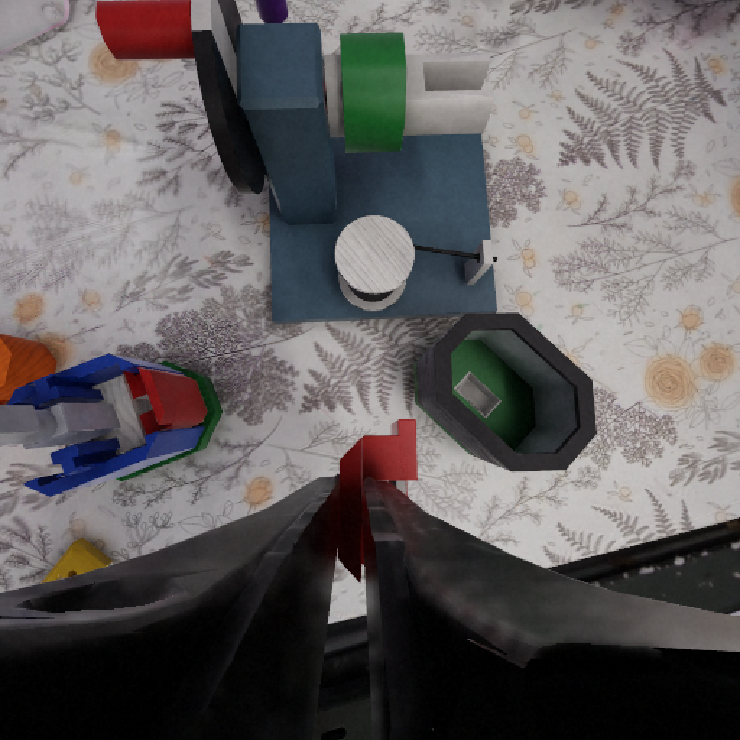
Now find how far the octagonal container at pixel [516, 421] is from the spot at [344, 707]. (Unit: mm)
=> Approx. 213 mm
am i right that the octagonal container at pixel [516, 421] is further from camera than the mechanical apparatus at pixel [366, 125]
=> Yes
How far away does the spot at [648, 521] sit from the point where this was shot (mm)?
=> Approx. 274 mm
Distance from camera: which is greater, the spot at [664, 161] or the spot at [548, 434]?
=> The spot at [664, 161]
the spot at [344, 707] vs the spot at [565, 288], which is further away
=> The spot at [565, 288]
